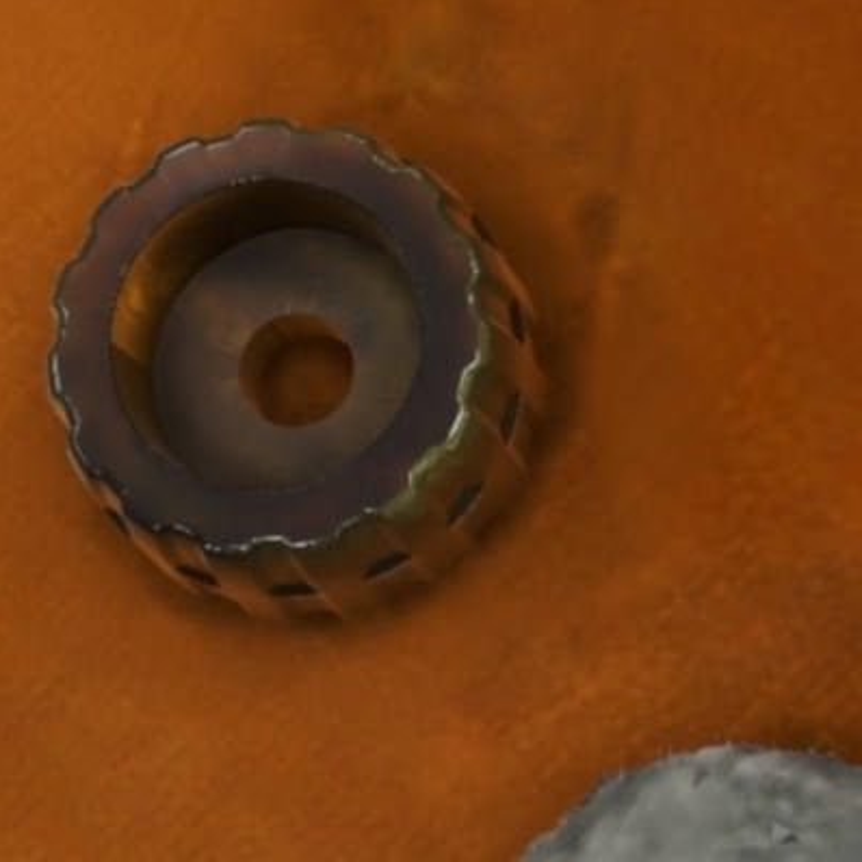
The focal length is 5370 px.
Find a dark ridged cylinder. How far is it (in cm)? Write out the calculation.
Location: (178, 406)
Endpoints: (114, 187), (471, 544)
Apparent size = √((471 − 114)² + (544 − 187)²) = 505 px
True size ≈ 6.5 cm
Depth = focal length × true size / apparent size = 5370 × 6.5 / 505 = 69.1 cm
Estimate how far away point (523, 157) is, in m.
0.710
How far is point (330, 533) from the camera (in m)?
0.668
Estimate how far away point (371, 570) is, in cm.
68.0
